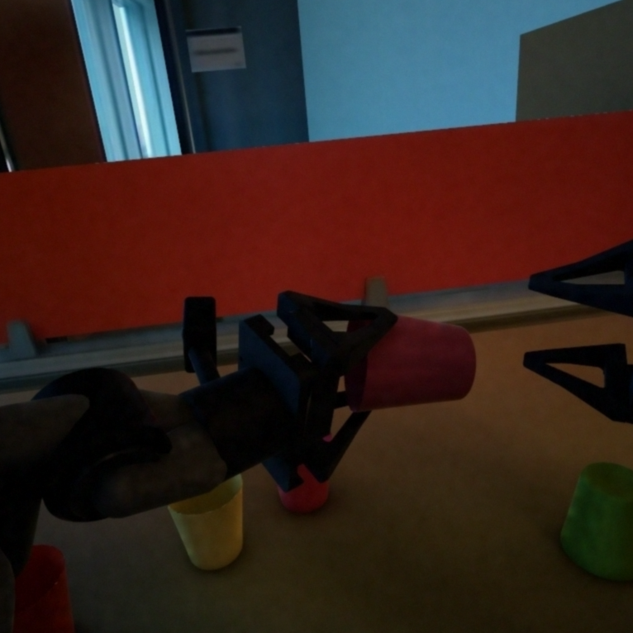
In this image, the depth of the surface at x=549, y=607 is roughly 0.437 metres.
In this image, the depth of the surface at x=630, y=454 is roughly 0.614 metres.
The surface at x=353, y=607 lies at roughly 0.453 metres from the camera.
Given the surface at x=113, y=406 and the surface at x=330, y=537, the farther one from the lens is the surface at x=330, y=537.
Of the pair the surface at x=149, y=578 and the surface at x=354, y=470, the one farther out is the surface at x=354, y=470.
